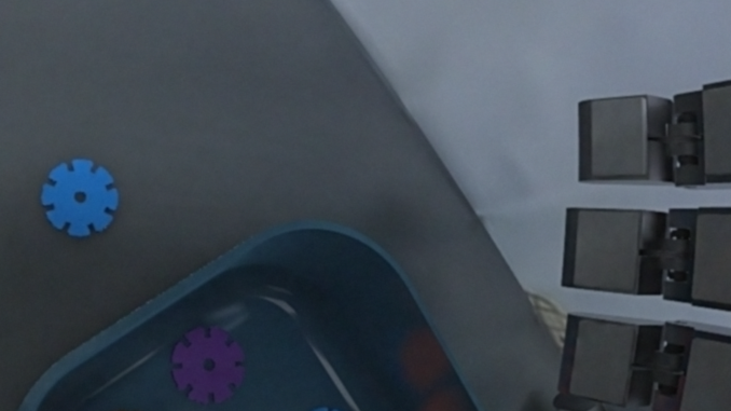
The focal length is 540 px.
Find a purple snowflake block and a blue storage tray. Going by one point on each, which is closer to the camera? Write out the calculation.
Purple snowflake block: pixel (195, 338), depth ≈ 20.8 cm
Blue storage tray: pixel (342, 350), depth ≈ 24.2 cm
Compare the depths: 20.8 < 24.2
Closer to the camera: purple snowflake block
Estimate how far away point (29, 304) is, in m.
0.178
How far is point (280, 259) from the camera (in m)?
0.217
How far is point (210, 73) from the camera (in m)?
0.245
